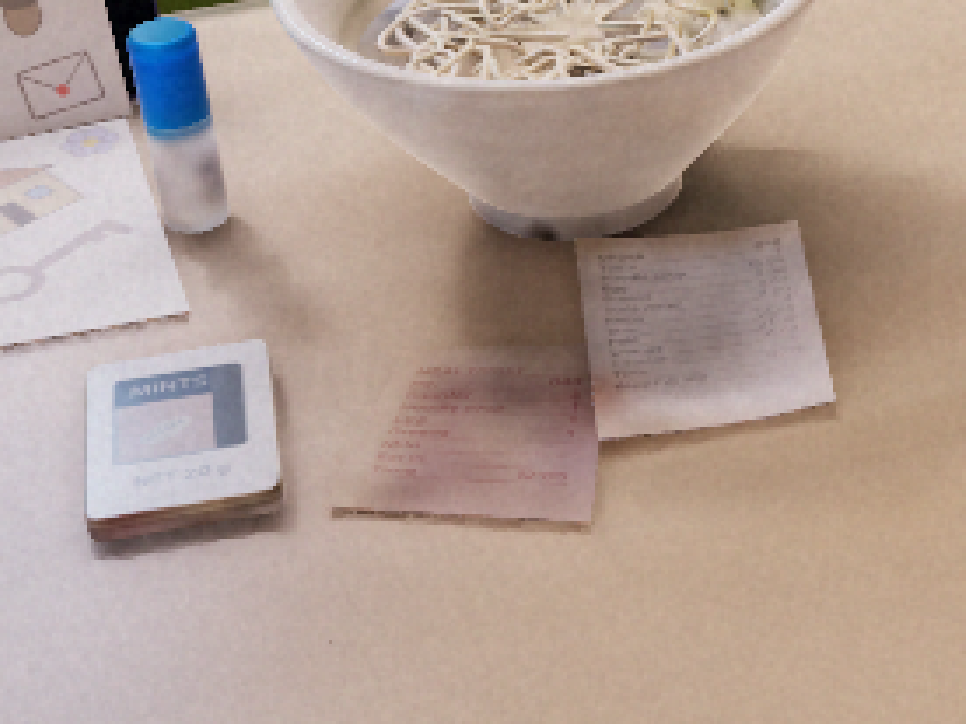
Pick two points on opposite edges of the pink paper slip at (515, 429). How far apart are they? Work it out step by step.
Real span ≈ 8.0 cm
Edge pixels: (368, 420), (597, 434)
Span in the image = √((597 - 368)² + (434 - 420)²) = 229 px
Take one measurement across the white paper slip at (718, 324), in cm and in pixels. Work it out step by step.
Real span ≈ 8.1 cm
Edge pixels: (588, 340), (814, 313)
Span in the image = √((814 - 588)² + (340 - 313)²) = 228 px
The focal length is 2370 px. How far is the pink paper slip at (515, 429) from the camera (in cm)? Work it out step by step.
Depth = focal length × real span / span in the image = 2370 × 8.0 / 229 = 82.8 cm
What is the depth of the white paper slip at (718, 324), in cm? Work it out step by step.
Depth = focal length × real span / span in the image = 2370 × 8.1 / 228 = 84.2 cm
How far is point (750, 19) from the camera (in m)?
0.91
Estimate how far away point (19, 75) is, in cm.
98.0
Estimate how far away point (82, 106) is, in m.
0.98
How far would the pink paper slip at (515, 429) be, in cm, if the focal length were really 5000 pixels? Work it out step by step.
Depth = focal length × real span / span in the image = 5000 × 8.0 / 229 = 174.7 cm
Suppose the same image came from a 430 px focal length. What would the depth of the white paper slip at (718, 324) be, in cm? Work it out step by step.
Depth = focal length × real span / span in the image = 430 × 8.1 / 228 = 15.3 cm
